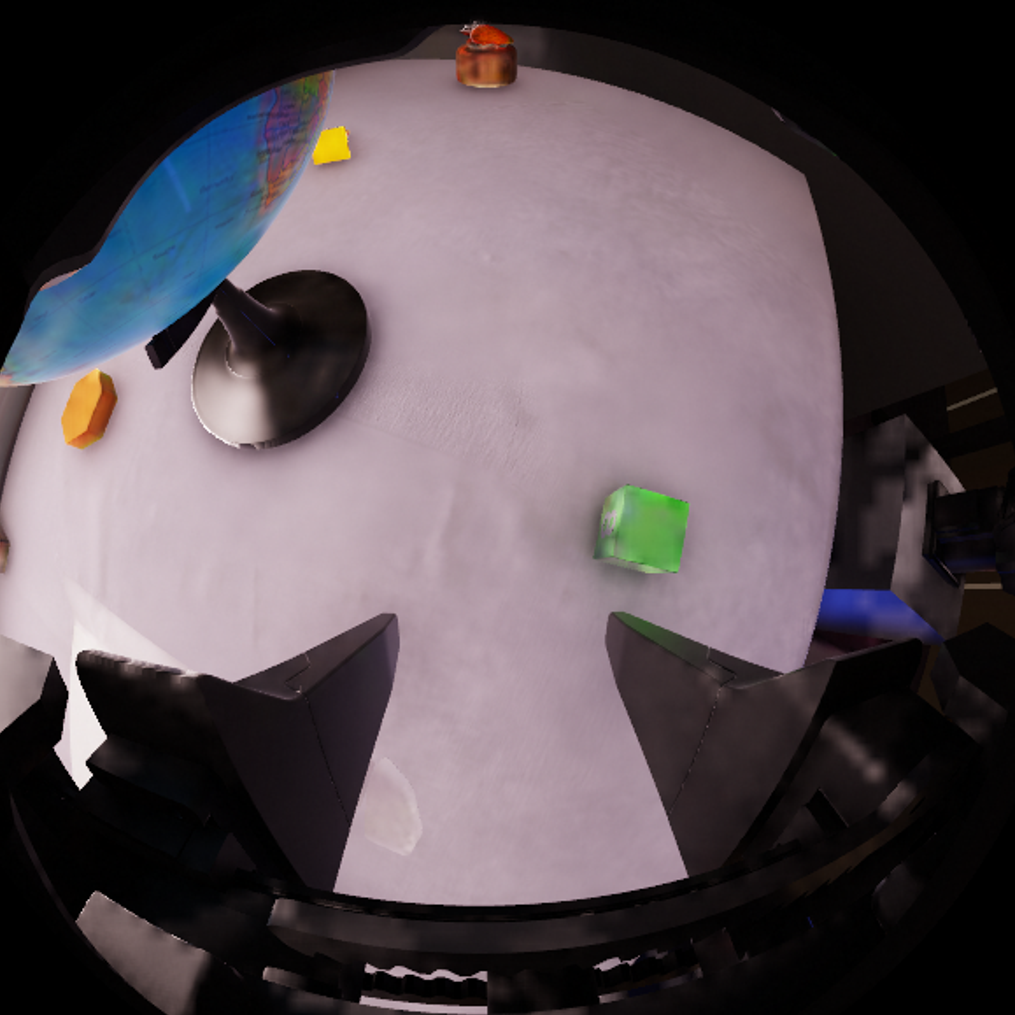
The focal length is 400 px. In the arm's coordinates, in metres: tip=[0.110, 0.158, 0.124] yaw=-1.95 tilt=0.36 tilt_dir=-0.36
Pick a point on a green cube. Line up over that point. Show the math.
Green cube: pixel (637, 542)
Going straight down, the gripper lands at: (497, 613)
Error right in the picture: about 0.049 m
Error up in the picture: about 0.027 m
Picture right, in the arm's axes = (cos(yaw), sin(yaw)) = (cos(-1.95), sin(-1.95)) = (-0.370, -0.929)
Picture up, in the arm's axes = (-sin(yaw), cos(yaw)) = (0.929, -0.370)
Move = error right * picture right + error up * picture up = 0.049 * (-0.370, -0.929) + 0.027 * (0.929, -0.370) = (0.007, -0.056) m
New position = tip + move = (0.110, 0.158) + (0.007, -0.056) = (0.117, 0.102) m
Distance to move = sqrt(0.007^2 + (-0.056)^2) = 0.056 m
Lined up before the move (within 0.02 m)? 0.056 >= 0.02, so no
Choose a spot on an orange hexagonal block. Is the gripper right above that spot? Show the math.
Orange hexagonal block: pixel (86, 425)
Going straight down, the gripper lands at: (497, 613)
Error right in the picture: about -0.247 m
Error up in the picture: about 0.099 m
Picture right, in the arm's axes = (cos(yaw), sin(yaw)) = (cos(-1.95), sin(-1.95)) = (-0.370, -0.929)
Picture up, in the arm's axes = (-sin(yaw), cos(yaw)) = (0.929, -0.370)
Move = error right * picture right + error up * picture up = -0.247 * (-0.370, -0.929) + 0.099 * (0.929, -0.370) = (0.183, 0.193) m
New position = tip + move = (0.110, 0.158) + (0.183, 0.193) = (0.293, 0.351) m
Distance to move = sqrt(0.183^2 + 0.193^2) = 0.266 m
Lined up (within 0.02 m)? 0.266 >= 0.02, so no
